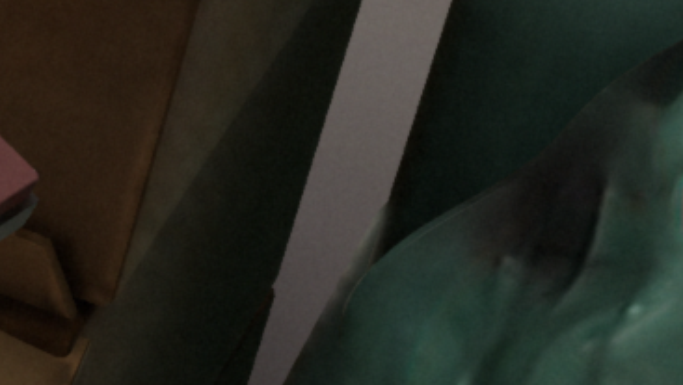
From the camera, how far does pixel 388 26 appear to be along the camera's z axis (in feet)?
4.837

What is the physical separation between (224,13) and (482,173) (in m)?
0.098

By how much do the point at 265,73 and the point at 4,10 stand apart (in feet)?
0.450

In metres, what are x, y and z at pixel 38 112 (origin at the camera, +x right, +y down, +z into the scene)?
(-0.050, -0.013, 0.764)

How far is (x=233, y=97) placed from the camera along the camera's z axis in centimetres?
83.4

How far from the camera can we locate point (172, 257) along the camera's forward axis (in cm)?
85.4

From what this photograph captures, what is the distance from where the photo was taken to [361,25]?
1.470 meters

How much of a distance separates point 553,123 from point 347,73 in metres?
0.585

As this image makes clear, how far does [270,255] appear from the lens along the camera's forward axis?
3.308 feet

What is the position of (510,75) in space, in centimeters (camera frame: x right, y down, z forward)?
(3.1, -2.1, 85.7)

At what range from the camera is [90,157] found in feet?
2.512

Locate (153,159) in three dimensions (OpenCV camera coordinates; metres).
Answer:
(-0.031, -0.005, 0.765)

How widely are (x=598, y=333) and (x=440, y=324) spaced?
4.4cm

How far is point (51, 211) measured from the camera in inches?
30.39

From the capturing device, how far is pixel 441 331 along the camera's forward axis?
32.50 inches

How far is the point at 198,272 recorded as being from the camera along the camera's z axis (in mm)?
899

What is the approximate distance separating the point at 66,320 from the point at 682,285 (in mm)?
105

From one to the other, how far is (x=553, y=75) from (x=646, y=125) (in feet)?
0.170
